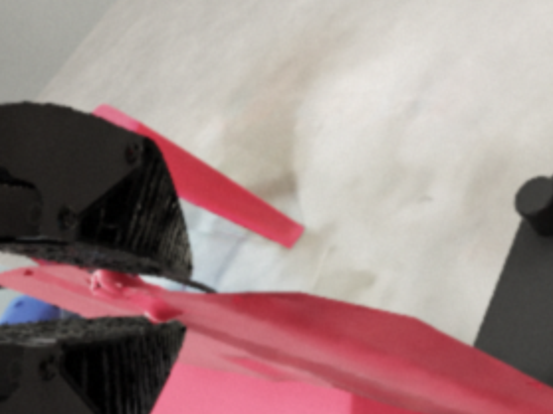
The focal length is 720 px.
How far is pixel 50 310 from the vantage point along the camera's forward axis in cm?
42.2

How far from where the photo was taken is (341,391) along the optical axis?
0.754ft

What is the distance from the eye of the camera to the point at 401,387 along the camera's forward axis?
16.7 centimetres

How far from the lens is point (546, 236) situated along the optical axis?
2.473 ft

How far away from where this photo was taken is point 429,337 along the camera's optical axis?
0.122 meters

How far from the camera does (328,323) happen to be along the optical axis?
0.142 m

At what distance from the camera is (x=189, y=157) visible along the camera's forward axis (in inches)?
62.59

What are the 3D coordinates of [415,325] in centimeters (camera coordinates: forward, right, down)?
(11.8, 2.3, 2.0)

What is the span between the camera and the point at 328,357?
16.5 cm

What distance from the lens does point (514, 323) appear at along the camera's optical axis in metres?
0.725
